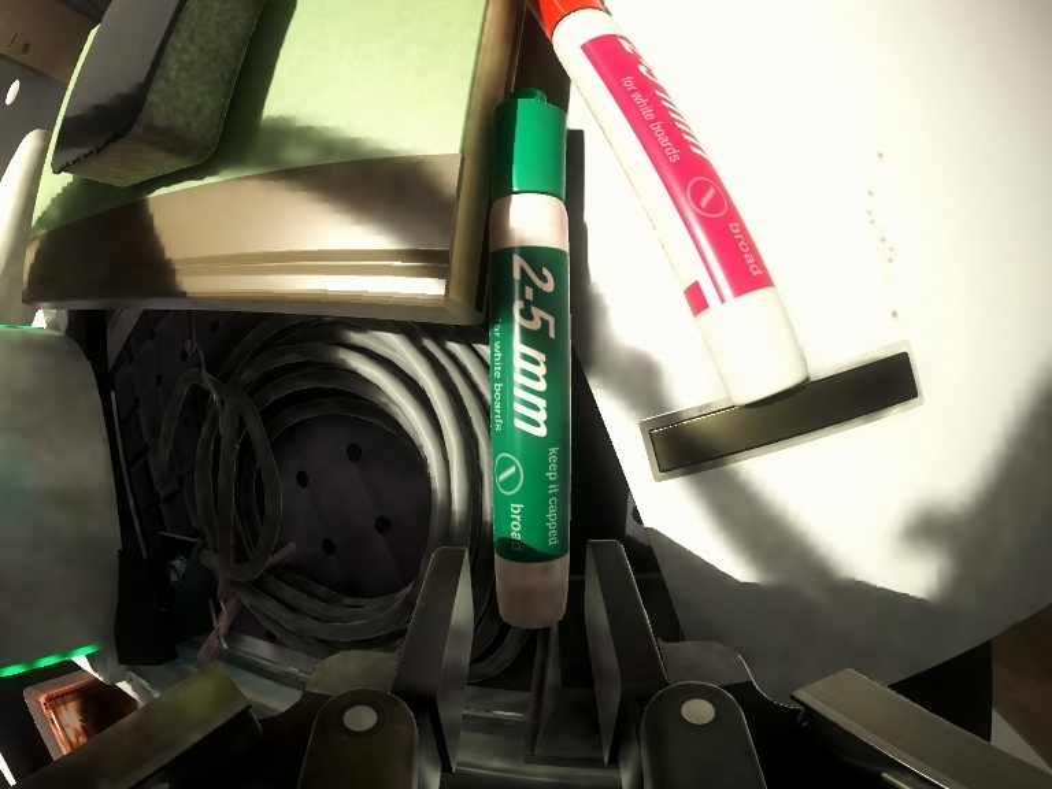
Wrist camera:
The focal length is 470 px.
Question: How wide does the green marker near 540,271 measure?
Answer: 1.7cm.

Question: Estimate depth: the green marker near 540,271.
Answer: 9.1cm.

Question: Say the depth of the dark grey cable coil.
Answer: 13.9cm.

